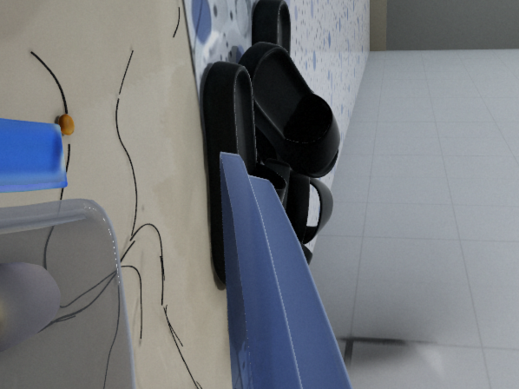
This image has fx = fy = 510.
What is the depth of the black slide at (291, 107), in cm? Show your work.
Physical size ≈ 8.6 cm
Endpoints: (261, 131), (312, 91)
Size in the image = √((312 − 261)² + (131 − 91)²) = 65 px
Distance from the camera = focal length × physical size ÷ size in the image = 510 × 8.6 ÷ 65 = 67.5 cm
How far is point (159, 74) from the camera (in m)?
0.428
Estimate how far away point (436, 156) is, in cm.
184.6
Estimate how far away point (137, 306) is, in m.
0.401
